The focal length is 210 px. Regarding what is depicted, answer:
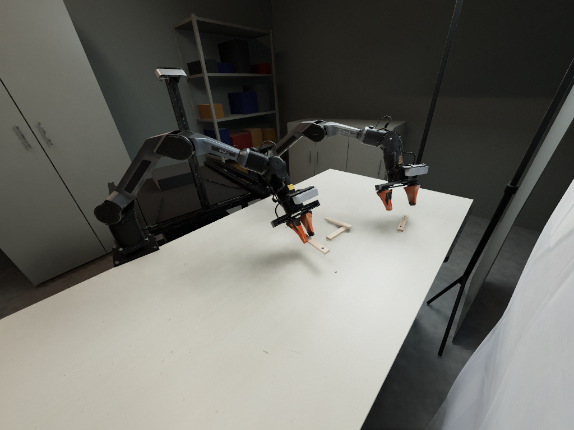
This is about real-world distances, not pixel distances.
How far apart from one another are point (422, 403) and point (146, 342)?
3.675ft

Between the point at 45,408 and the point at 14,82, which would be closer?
the point at 45,408

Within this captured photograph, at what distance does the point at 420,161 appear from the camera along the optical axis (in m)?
1.370

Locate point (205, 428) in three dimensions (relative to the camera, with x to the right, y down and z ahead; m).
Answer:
(-0.121, 0.317, 0.318)

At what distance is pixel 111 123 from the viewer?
1.635m

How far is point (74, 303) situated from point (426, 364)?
1.395 metres

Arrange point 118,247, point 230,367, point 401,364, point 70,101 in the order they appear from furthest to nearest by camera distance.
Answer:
point 70,101, point 401,364, point 118,247, point 230,367

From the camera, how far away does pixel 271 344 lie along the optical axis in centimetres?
41.9

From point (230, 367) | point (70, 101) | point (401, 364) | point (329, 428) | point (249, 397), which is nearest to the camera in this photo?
point (329, 428)

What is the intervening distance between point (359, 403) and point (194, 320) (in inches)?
13.80

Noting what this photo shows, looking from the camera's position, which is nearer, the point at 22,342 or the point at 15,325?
the point at 22,342

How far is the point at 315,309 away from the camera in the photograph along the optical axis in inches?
18.86

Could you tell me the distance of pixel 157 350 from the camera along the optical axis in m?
0.421

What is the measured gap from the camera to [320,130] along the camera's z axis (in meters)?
0.779

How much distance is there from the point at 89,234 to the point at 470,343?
265.6 cm

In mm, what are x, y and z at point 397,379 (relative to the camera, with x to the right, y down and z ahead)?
(510, 757, 987)

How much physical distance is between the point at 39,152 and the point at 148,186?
0.833m

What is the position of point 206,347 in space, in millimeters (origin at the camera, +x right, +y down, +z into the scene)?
(-159, 261, 420)

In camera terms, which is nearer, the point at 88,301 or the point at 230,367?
the point at 230,367

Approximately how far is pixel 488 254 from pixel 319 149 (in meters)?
1.718

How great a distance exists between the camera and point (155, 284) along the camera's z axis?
57.2 cm

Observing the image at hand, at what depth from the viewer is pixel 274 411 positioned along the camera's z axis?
330 mm

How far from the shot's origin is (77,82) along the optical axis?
144.0 cm
